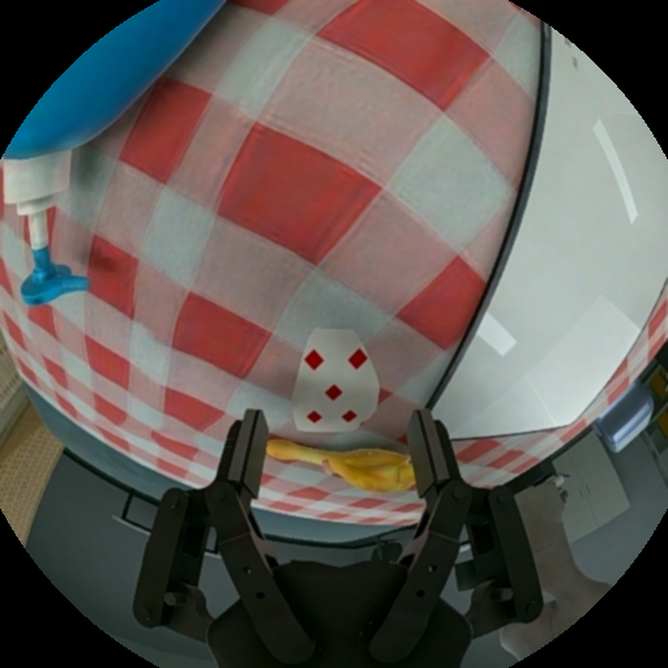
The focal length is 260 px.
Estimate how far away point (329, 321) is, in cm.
12.2
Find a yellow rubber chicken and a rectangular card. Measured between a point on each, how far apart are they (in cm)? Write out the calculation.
Yellow rubber chicken: pixel (358, 465), depth ~ 16.7 cm
Rectangular card: pixel (338, 364), depth ~ 13.6 cm
Difference across the image ~ 7.8 cm
Depth difference = 16.7 - 13.6 = 3.1 cm
Total distance = sqrt(difference across the image**2 + depth difference**2) = sqrt(7.8**2 + 3.1**2) = 8.4 cm
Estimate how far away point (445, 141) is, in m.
0.073
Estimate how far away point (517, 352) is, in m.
0.130
